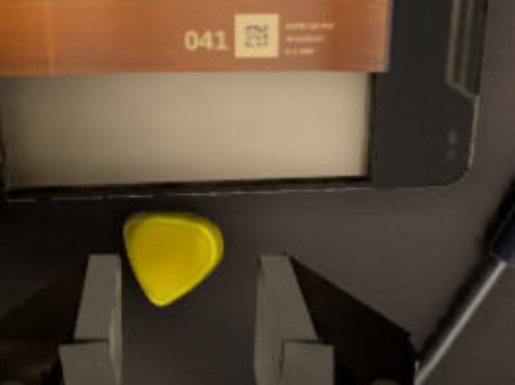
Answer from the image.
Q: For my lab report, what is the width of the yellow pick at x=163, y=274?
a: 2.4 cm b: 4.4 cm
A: a: 2.4 cm
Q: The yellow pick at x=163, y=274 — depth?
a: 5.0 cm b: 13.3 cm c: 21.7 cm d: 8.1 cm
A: c: 21.7 cm
